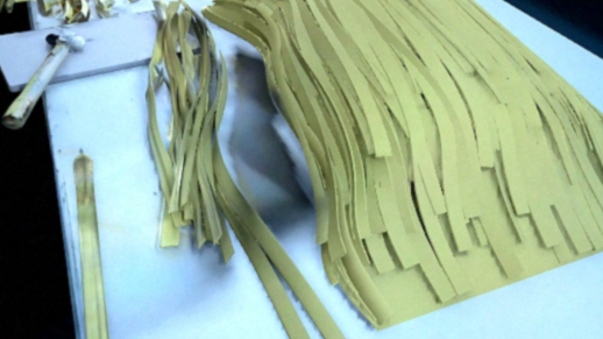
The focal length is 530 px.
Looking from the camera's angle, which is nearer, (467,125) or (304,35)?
(467,125)

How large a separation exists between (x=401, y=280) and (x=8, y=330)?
4.005 feet

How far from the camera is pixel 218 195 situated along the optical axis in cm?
76.1

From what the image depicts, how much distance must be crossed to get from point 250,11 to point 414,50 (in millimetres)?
435

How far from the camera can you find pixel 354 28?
34.75 inches

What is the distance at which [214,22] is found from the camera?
3.915 ft

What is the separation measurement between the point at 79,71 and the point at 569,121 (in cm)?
84.4

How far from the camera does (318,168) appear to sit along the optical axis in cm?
80.0

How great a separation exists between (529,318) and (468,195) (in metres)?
0.168

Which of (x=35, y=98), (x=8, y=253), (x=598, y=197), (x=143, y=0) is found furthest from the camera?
(x=8, y=253)

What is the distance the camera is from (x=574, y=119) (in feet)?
2.760

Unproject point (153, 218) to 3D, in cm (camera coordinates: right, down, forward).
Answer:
(-20.3, 6.7, 72.1)

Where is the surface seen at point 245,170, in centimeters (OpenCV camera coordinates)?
(-8.8, 0.2, 81.8)

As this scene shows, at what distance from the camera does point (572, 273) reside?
721 millimetres

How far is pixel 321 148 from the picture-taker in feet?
2.650

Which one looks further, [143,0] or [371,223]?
[143,0]

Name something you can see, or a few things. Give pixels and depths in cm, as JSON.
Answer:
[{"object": "hammer", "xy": [18, 119], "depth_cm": 81.6}]

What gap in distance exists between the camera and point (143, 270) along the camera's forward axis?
651 millimetres
